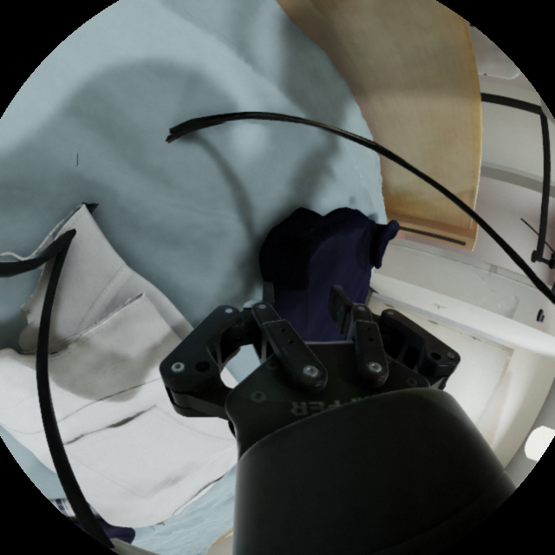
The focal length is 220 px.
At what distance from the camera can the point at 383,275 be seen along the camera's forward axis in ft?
4.774

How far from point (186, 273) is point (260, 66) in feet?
0.588

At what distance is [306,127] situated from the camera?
167 millimetres

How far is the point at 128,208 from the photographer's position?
0.340 ft

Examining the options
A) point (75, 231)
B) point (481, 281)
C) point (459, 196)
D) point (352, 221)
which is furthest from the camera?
point (481, 281)

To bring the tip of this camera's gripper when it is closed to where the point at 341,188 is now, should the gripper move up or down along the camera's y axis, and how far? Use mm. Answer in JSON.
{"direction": "up", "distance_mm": 109}

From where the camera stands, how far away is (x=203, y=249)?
0.507 feet

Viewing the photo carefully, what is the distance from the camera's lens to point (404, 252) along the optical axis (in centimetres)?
138.6

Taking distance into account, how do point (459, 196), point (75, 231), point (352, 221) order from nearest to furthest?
point (75, 231) < point (352, 221) < point (459, 196)

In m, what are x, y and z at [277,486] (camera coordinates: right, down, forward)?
(0.000, 0.039, 0.028)

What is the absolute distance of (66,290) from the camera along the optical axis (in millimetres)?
86

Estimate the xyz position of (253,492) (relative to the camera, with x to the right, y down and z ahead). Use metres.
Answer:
(-0.005, 0.044, 0.030)

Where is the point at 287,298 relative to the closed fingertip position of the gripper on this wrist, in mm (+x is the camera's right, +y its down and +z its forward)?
(-10, 5, 14)

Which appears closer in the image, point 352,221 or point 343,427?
point 343,427

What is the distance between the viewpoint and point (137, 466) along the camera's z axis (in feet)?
0.419

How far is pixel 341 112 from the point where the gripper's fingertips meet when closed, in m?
0.210

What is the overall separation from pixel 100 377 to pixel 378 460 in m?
0.136

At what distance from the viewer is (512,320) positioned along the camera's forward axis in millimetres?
781

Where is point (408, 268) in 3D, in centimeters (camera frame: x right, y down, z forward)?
(90.8, -6.3, 134.7)

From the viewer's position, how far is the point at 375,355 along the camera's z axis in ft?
0.259

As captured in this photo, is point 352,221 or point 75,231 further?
point 352,221

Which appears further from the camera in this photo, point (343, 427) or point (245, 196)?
point (245, 196)

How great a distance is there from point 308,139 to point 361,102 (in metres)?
0.116

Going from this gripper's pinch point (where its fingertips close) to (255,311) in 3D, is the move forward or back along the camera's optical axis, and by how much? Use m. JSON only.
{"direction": "back", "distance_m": 0.057}

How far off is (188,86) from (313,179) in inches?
5.47

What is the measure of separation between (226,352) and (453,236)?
0.475 meters

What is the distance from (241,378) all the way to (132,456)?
0.488 ft
